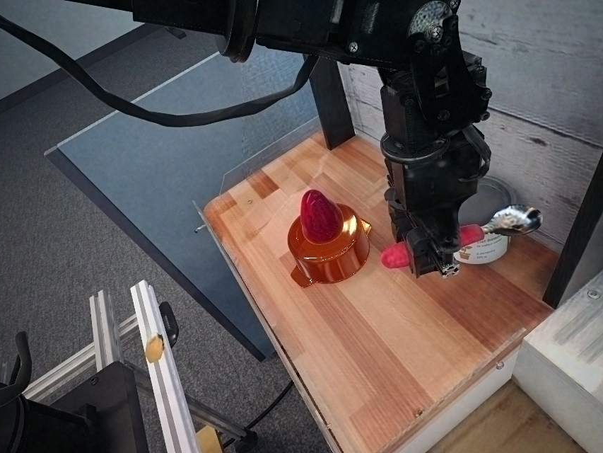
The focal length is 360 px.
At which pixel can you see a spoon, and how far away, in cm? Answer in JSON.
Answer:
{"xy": [516, 214], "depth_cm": 27.2}

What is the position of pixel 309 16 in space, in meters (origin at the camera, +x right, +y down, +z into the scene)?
(0.003, -0.078, 0.132)

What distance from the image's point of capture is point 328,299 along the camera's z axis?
1.152ft

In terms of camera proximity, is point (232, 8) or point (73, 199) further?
point (73, 199)

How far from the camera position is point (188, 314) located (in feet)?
3.58

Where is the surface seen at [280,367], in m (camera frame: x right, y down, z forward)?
(-0.052, 0.349, 0.885)

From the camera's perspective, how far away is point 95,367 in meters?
0.45

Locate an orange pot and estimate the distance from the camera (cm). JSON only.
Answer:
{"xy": [352, 255], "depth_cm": 34.4}

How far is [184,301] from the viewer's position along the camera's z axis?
1.13 meters

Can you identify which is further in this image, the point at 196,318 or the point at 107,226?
the point at 107,226

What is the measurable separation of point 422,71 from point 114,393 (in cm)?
37.0

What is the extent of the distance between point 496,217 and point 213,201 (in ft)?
1.23

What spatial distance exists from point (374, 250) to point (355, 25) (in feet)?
0.87

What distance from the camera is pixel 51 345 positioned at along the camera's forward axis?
1.19 meters

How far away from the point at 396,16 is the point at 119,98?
11.8 cm

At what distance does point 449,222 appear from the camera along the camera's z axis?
0.690ft

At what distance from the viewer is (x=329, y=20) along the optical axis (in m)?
0.14

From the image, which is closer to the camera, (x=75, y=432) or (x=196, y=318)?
(x=75, y=432)

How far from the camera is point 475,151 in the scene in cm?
19.6
